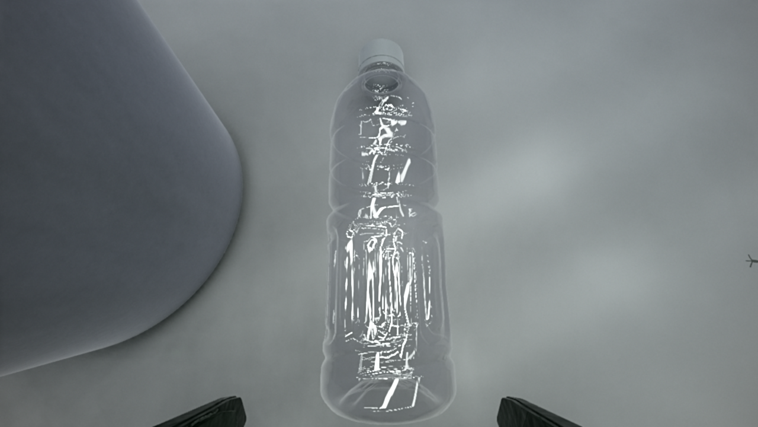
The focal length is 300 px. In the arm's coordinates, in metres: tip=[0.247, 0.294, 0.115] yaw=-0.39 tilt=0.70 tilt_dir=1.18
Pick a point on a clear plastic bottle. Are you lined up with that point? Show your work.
Clear plastic bottle: pixel (373, 298)
Spot straight below the gripper: (370, 369)
Gap right in the picture ≈ 0.002 m
Gap up in the picture ≈ 0.028 m
Picture right, in the arm's axes = (cos(yaw), sin(yaw)) = (cos(-0.39), sin(-0.39)) = (0.925, -0.380)
Picture up, in the arm's axes = (-sin(yaw), cos(yaw)) = (0.380, 0.925)
Move = gap right · picture right + gap up · picture up = 0.002 · (0.925, -0.380) + 0.028 · (0.380, 0.925) = (0.012, 0.025) m
Goal = tip + move = (0.247, 0.294) + (0.012, 0.025) = (0.259, 0.319) m
Distance to move = √(0.012² + 0.025²) = 0.028 m
Lined up (within 0.02 m)? 0.028 ≥ 0.02, so no
